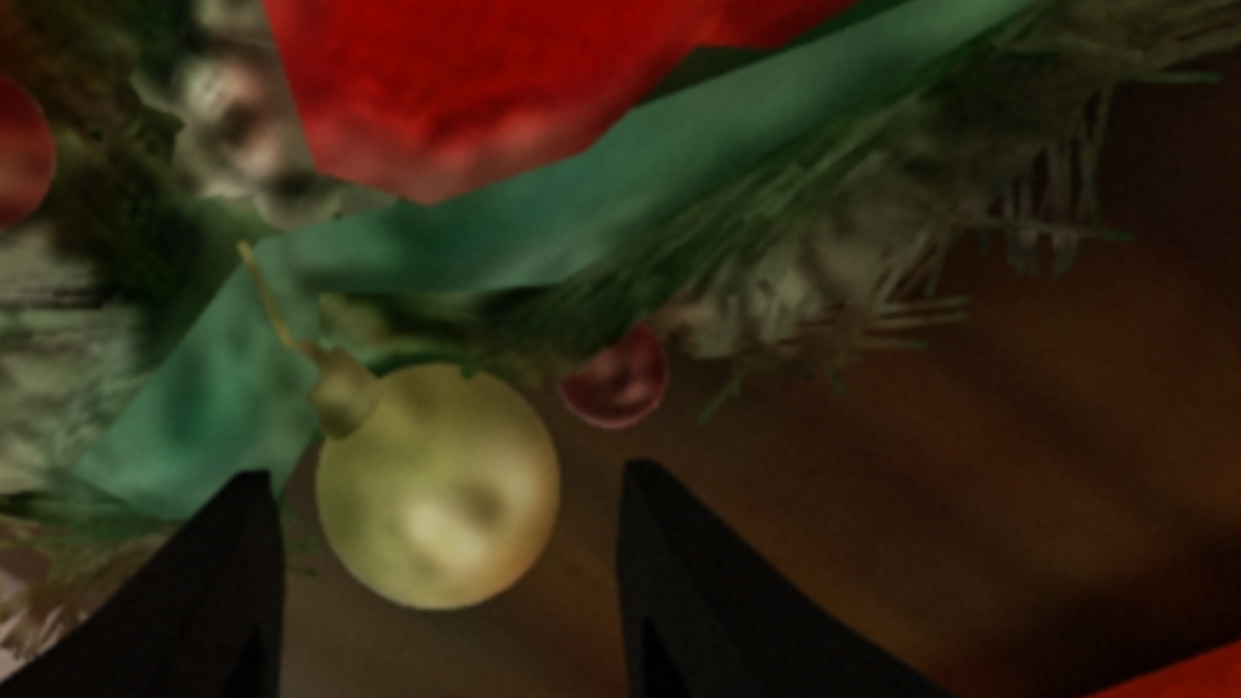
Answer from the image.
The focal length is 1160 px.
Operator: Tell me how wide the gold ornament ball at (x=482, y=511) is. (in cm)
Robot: 2
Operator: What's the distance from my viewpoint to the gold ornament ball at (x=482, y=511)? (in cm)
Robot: 11
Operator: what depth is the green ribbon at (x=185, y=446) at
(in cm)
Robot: 11
